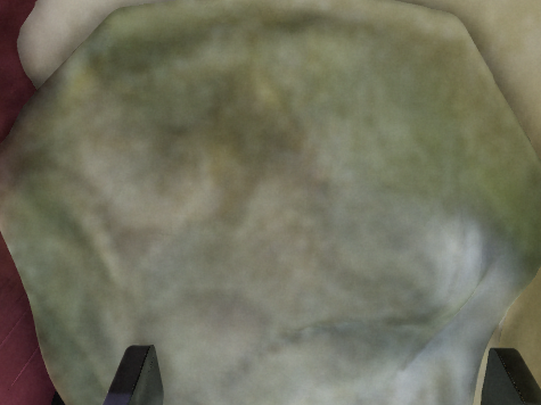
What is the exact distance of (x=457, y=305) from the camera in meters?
0.126

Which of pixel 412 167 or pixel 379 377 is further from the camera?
pixel 379 377

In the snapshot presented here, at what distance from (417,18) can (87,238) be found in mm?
143

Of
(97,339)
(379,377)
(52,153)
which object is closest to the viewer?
(379,377)

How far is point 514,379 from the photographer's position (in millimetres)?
109

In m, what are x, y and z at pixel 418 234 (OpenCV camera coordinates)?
(0.038, 0.008, 0.115)

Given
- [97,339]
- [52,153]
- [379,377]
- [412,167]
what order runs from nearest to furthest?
[412,167], [379,377], [52,153], [97,339]

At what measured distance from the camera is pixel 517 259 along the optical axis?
0.140 m

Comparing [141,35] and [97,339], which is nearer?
[141,35]

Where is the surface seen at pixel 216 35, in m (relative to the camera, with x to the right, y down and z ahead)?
(-0.017, -0.054, 0.148)

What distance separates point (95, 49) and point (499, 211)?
14.1 cm

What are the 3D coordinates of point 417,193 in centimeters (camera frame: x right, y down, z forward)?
(3.8, -0.2, 11.8)

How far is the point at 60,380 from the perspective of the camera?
20.5cm

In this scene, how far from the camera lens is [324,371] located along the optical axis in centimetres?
15.1

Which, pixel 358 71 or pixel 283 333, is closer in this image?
pixel 358 71

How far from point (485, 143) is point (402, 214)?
54mm

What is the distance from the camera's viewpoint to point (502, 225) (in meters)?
0.138

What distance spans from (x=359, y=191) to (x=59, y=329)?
0.155 m

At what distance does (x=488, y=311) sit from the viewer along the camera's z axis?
0.479ft

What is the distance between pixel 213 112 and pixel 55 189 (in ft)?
0.210

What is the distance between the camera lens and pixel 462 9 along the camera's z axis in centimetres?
15.9

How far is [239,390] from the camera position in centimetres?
15.9

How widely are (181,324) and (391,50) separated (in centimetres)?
11.8
